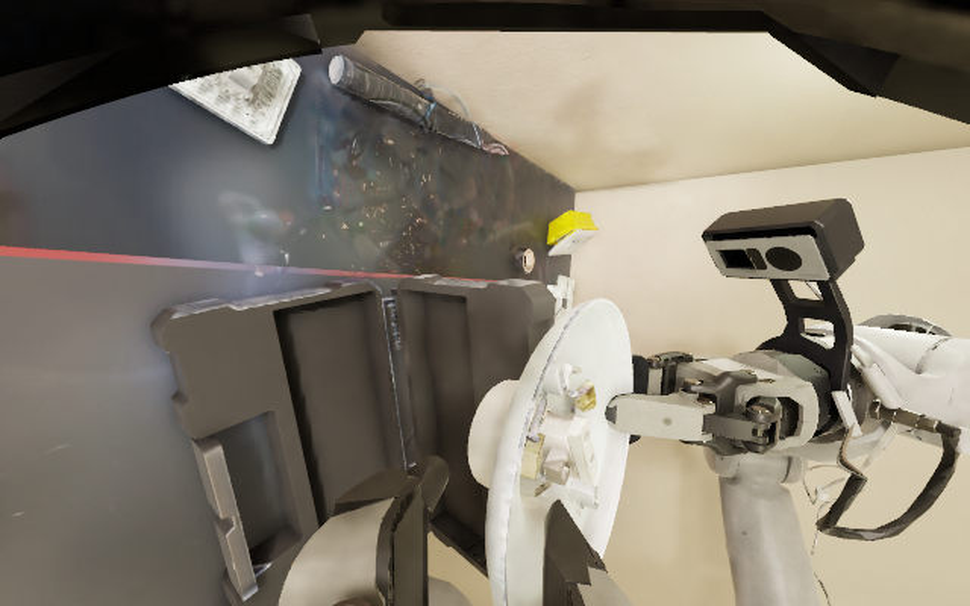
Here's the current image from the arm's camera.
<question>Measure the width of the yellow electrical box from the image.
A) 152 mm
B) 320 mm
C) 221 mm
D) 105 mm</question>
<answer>D</answer>
